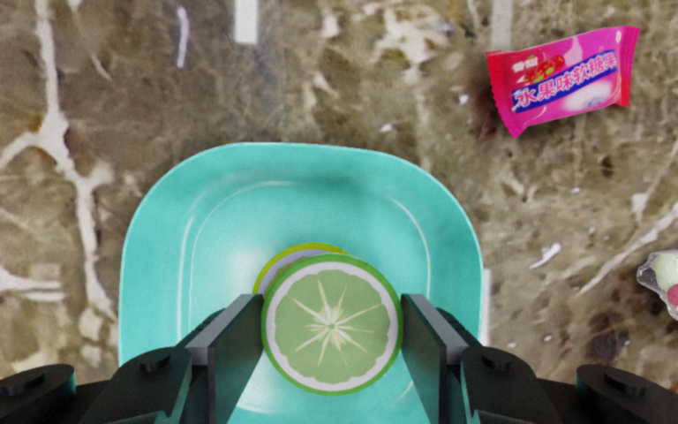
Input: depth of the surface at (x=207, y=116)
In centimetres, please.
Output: Approx. 11.7 cm
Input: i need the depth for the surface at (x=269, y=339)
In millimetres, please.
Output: Approx. 92 mm
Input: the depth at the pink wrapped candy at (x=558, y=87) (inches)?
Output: Approx. 4.1 in
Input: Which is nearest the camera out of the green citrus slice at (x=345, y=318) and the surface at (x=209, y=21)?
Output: The green citrus slice at (x=345, y=318)
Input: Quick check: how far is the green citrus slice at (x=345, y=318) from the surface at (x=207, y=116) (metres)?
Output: Approx. 0.103 m
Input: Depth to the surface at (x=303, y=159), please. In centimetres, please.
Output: Approx. 10.6 cm
